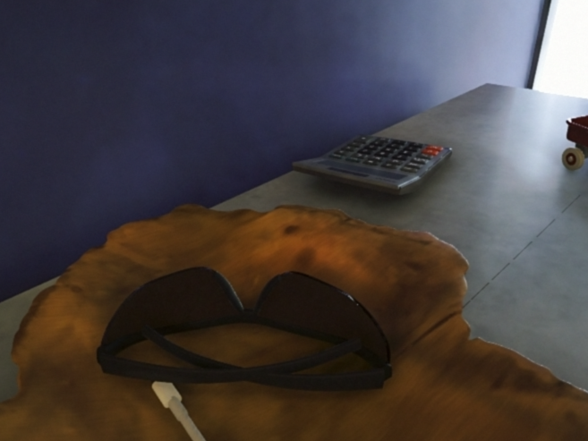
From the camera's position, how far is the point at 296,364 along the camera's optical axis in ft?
0.726

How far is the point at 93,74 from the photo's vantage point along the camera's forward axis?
1.135 ft

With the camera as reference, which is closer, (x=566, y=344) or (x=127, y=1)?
(x=566, y=344)

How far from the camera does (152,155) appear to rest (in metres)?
0.405

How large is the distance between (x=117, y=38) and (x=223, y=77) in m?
0.106

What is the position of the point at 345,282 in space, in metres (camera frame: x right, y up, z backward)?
(0.029, -0.035, -0.286)

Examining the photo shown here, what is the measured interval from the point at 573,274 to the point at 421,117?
13.08 inches

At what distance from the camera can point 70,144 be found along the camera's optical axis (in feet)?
1.144

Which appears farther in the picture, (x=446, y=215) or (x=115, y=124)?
(x=446, y=215)

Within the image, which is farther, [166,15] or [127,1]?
[166,15]

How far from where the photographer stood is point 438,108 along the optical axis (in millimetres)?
657

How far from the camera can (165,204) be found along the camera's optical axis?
1.413 feet

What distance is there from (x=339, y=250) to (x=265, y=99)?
0.236m

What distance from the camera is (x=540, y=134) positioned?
0.563 m

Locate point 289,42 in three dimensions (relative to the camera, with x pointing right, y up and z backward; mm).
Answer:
(-5, 173, -484)

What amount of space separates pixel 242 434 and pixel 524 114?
55.0 cm

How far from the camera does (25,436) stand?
188 mm
